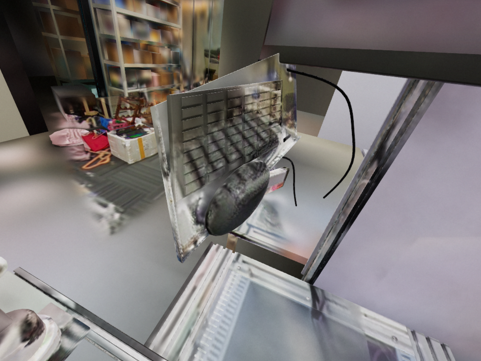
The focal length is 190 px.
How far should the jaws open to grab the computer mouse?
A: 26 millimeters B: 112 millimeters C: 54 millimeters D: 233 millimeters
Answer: C: 54 millimeters
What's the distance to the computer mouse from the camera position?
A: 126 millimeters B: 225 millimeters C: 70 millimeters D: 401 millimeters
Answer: B: 225 millimeters
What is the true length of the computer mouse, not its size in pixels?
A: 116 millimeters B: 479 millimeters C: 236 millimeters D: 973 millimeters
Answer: A: 116 millimeters
